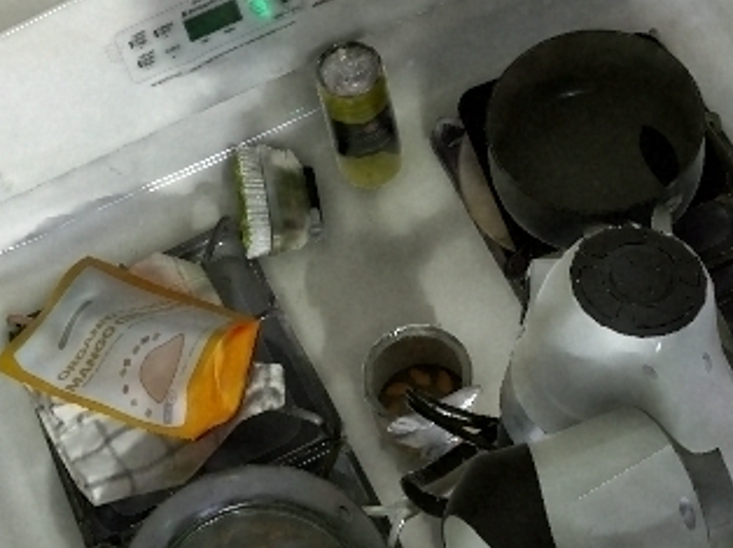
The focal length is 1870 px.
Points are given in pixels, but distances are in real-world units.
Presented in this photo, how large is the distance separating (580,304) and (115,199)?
719mm

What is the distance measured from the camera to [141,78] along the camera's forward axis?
143.6 cm

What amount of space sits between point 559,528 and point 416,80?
0.759 m

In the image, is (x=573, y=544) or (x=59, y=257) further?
(x=59, y=257)

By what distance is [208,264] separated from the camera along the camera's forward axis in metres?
1.583

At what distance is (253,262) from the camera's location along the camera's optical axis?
1556mm

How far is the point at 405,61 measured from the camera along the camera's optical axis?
160.9 cm

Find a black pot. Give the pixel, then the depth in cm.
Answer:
(542, 131), 152.3 cm

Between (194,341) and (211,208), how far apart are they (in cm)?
22.2

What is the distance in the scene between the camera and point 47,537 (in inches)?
58.09

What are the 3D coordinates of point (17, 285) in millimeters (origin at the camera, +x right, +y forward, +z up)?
(-297, 1582, -10)

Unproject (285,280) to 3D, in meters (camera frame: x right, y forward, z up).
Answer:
(-0.067, 1.554, -0.006)

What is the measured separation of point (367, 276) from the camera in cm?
154.7

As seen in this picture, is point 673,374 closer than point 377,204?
Yes

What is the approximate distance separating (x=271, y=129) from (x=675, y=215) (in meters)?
0.362

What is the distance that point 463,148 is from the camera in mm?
1535

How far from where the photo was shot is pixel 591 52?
58.65 inches
